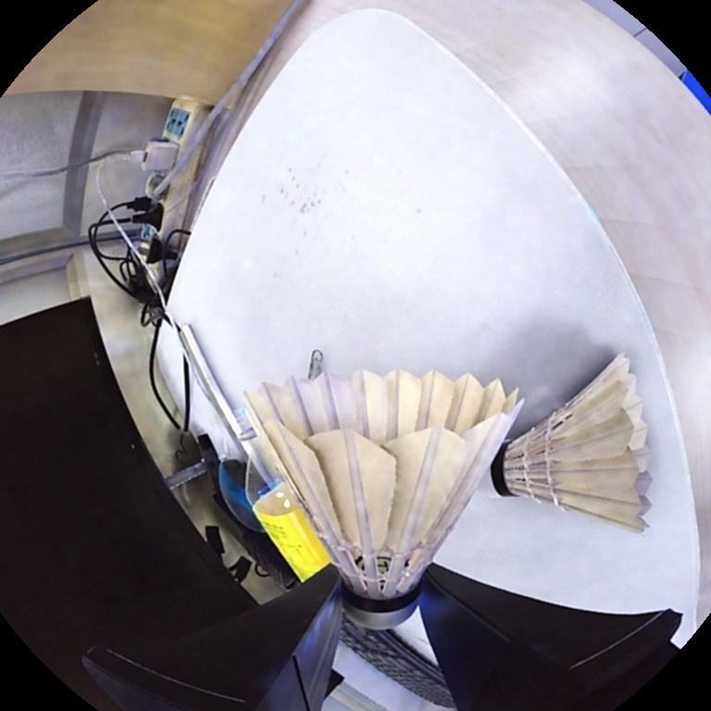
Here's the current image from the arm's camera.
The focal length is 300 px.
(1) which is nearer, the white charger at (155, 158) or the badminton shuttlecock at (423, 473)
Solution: The badminton shuttlecock
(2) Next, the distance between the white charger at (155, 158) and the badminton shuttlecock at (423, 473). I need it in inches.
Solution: 15.5 inches
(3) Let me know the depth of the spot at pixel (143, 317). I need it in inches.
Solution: 14.2 inches
